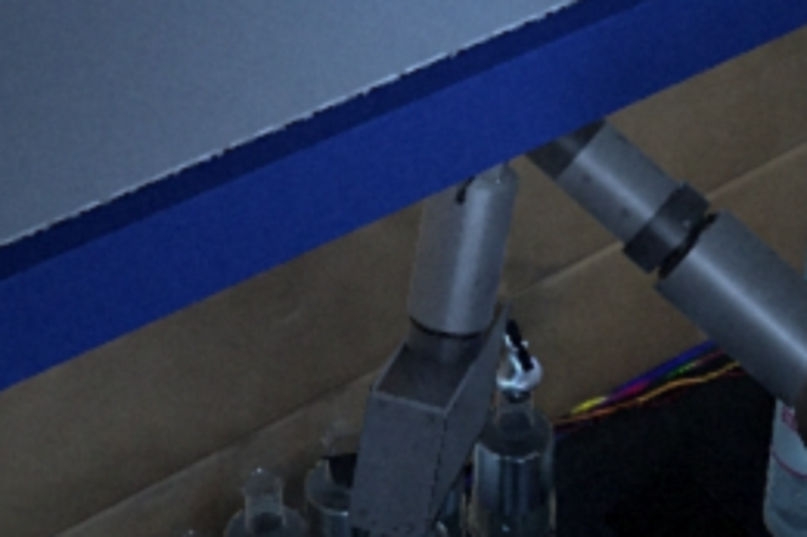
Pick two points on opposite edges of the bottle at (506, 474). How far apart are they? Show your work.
True span ≈ 5.6 cm
Edge pixels: (471, 474), (551, 474)
Span in the image = 551 - 471 = 80 px
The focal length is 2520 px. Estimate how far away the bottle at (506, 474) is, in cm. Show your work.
Depth = focal length × true span / span in the image = 2520 × 5.6 / 80 = 176.4 cm
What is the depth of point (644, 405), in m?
1.918
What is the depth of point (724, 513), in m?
1.836
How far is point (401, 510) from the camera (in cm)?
136.2
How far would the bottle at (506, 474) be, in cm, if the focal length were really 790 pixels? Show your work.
Depth = focal length × true span / span in the image = 790 × 5.6 / 80 = 55.3 cm
